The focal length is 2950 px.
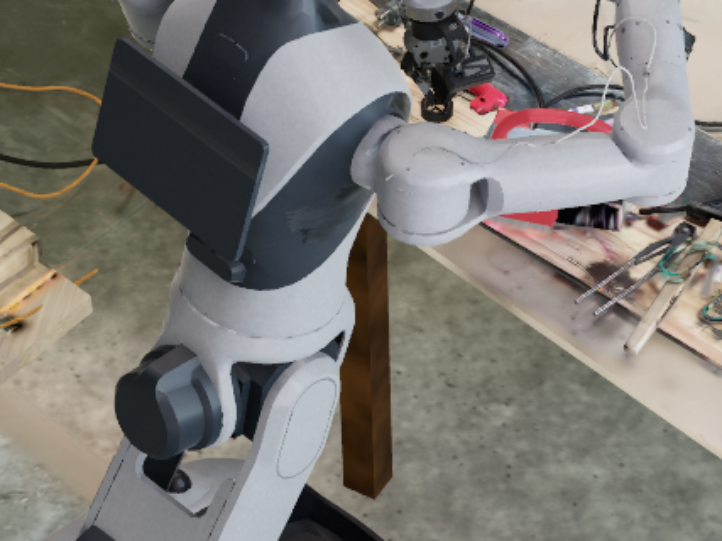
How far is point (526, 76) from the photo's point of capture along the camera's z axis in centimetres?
434.4

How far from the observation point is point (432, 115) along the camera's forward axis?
4287 mm

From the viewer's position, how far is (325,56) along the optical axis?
3.567 m

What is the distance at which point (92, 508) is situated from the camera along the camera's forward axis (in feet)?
13.428

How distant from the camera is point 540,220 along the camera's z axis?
410.7 centimetres

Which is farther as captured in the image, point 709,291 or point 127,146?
point 709,291

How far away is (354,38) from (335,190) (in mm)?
189

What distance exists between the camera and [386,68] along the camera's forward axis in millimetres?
3631

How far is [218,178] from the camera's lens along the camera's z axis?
3.578 metres

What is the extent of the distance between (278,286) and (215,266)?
8.5 cm

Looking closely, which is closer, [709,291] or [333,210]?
[333,210]

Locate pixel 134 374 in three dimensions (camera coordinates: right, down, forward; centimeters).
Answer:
(-29.7, 13.6, 386.6)

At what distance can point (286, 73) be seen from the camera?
356.2 centimetres

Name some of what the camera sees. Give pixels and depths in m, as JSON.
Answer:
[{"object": "wood handled hammer", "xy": [678, 286], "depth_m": 4.025}, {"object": "purple handled screwdriver", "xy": [494, 36], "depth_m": 4.397}]

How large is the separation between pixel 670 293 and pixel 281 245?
60.2 cm

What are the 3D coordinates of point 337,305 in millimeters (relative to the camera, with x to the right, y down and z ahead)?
(-31, 46, 3889)
